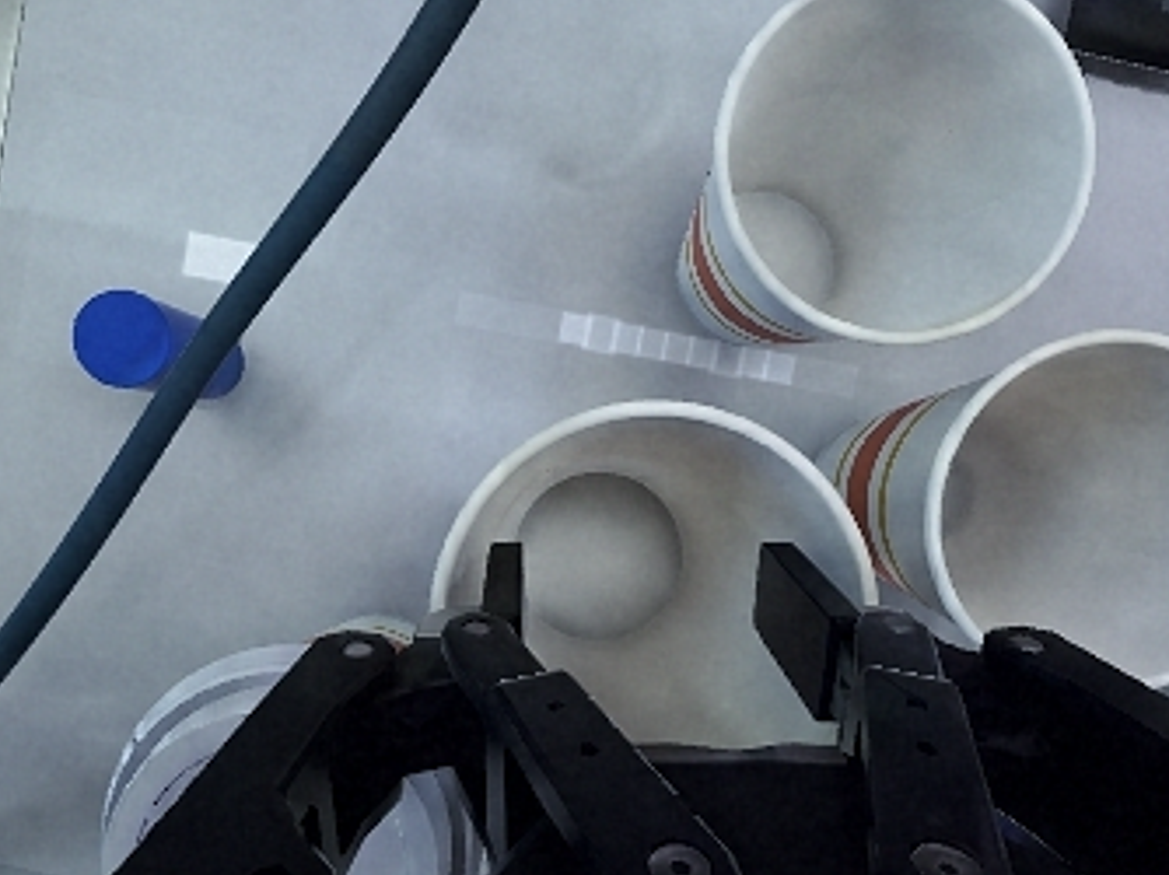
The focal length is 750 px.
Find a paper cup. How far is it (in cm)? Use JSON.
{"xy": [866, 138], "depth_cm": 23.3}
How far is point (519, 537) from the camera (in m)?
0.253
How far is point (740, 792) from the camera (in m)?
0.090
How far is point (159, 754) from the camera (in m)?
0.163
